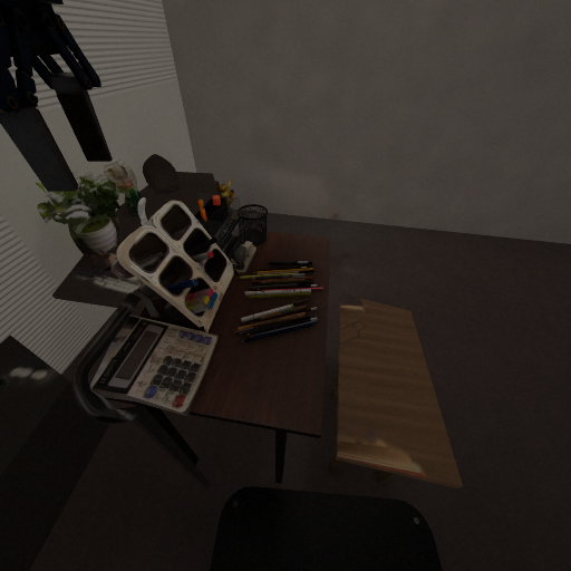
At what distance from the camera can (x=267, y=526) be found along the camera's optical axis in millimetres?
586

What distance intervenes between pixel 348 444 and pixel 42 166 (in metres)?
0.751

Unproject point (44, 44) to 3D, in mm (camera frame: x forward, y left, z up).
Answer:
(182, 169, 169)

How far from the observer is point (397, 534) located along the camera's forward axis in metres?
0.583

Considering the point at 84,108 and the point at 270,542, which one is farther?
the point at 270,542

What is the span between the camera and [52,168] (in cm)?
19.4

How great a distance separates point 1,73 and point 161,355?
440 millimetres

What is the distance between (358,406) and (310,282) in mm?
373

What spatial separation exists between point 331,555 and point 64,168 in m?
0.804

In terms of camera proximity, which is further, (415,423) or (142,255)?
(415,423)

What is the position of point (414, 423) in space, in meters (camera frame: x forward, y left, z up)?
(0.688, -0.341, -0.365)

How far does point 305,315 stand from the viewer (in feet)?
1.960

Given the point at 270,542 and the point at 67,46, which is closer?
the point at 67,46

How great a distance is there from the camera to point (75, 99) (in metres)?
0.221

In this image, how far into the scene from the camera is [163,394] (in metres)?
0.444

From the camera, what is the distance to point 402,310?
0.987 m

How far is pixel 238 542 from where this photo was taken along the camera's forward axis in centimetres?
56.7
